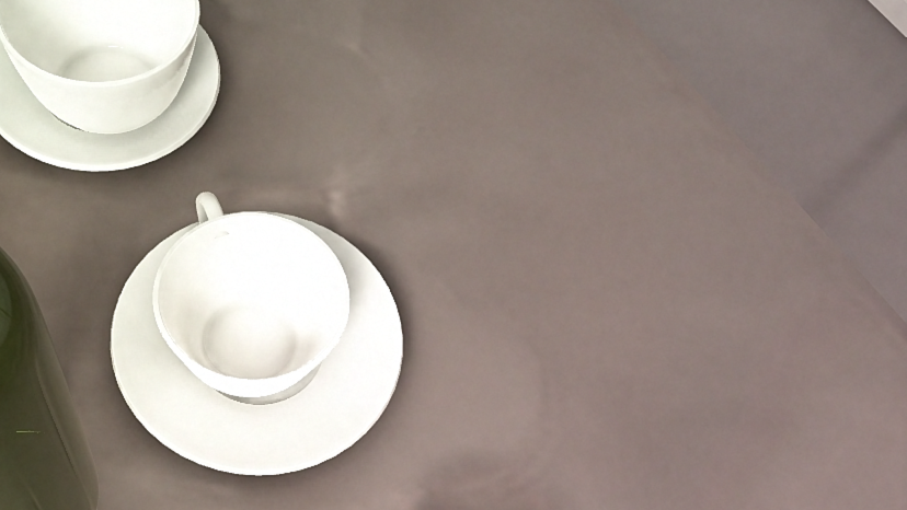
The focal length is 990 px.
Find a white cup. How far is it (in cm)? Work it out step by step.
Position in the image: (247, 276)
Opposite edges: (163, 259), (335, 345)
Size in pixels = √((335 - 163)² + (345 - 259)²) = 192 px
True size ≈ 9.0 cm
Distance from the camera = focal length · true size / size in pixels = 990 · 9.0 / 192 = 46.4 cm
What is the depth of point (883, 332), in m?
0.56
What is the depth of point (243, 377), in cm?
49.0
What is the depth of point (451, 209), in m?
0.56
